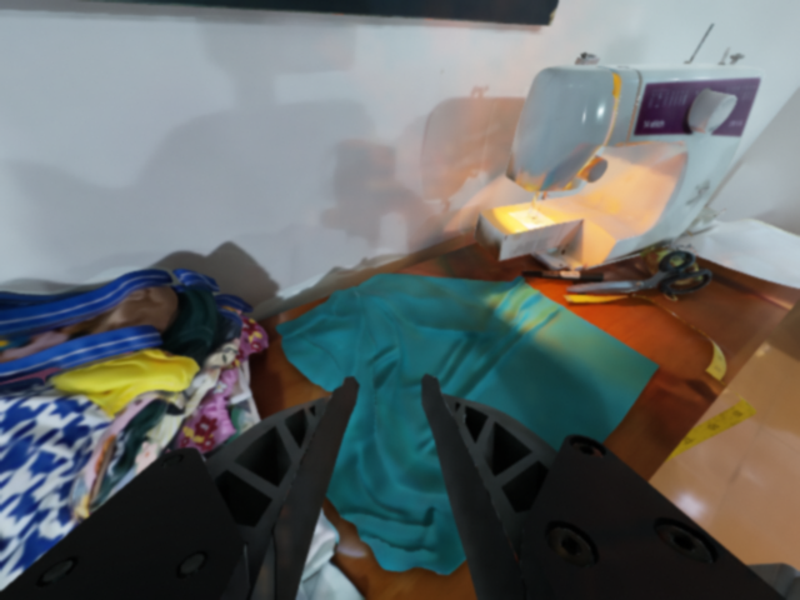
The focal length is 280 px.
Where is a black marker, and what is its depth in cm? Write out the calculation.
Position in the image: (594, 276)
Edges: (541, 276), (603, 276)
Size in the image = 603 − 541 = 62 px
True size ≈ 10.7 cm
Depth = focal length × true size ÷ size in the image = 280 × 10.7 ÷ 62 = 48.3 cm
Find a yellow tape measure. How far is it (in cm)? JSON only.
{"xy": [708, 426], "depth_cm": 37.9}
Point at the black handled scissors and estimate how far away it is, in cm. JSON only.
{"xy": [608, 288], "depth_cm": 49.5}
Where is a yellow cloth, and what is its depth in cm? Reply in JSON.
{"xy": [119, 378], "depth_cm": 21.8}
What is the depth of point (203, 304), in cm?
28.6
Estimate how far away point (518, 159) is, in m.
0.422
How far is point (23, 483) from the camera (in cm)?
18.0
